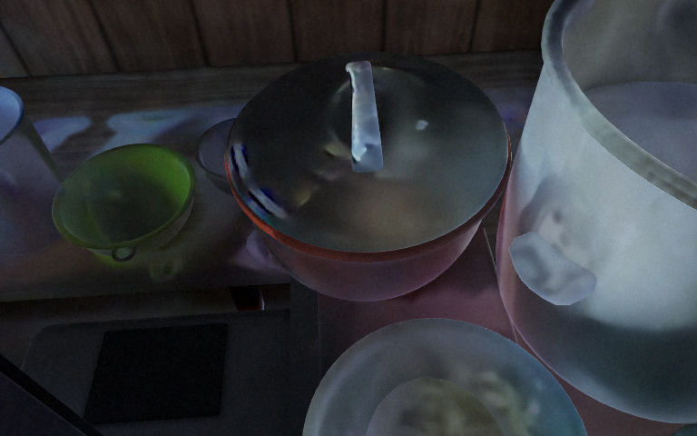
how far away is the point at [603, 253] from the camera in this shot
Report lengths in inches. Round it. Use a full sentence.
The distance from the camera to the point at [603, 253] comes out to 14 inches.

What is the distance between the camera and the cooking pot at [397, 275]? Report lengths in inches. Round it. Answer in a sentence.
The distance between the lens and the cooking pot at [397, 275] is 19 inches.

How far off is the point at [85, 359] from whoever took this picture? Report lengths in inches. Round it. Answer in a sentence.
The camera sees the point at [85, 359] at a depth of 32 inches.

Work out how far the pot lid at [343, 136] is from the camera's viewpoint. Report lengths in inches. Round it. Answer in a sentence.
The camera depth at the pot lid at [343, 136] is 19 inches.

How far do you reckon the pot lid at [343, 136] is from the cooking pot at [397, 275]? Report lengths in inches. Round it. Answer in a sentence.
The 3D distance between the pot lid at [343, 136] and the cooking pot at [397, 275] comes to 5 inches.

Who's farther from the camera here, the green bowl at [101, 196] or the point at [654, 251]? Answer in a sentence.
Checking the green bowl at [101, 196] against the point at [654, 251], the farther from the camera turns out to be the green bowl at [101, 196].

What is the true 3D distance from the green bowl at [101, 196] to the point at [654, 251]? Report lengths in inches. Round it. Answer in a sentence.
The green bowl at [101, 196] and the point at [654, 251] are 31 inches apart.

